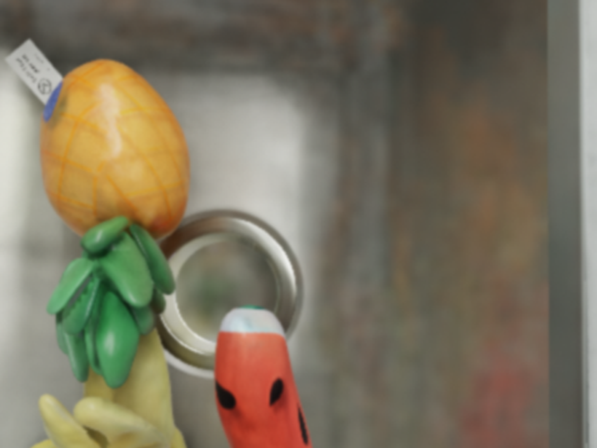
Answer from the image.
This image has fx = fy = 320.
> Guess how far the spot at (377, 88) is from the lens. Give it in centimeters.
24.7
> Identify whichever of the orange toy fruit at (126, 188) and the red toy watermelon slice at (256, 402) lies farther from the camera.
orange toy fruit
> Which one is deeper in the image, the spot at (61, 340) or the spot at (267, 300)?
spot at (267, 300)
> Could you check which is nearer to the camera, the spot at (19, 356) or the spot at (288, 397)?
spot at (288, 397)
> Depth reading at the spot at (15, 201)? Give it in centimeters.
21.1
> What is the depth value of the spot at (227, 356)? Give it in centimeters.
10.6
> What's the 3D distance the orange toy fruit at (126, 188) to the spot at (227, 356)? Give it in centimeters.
9.7
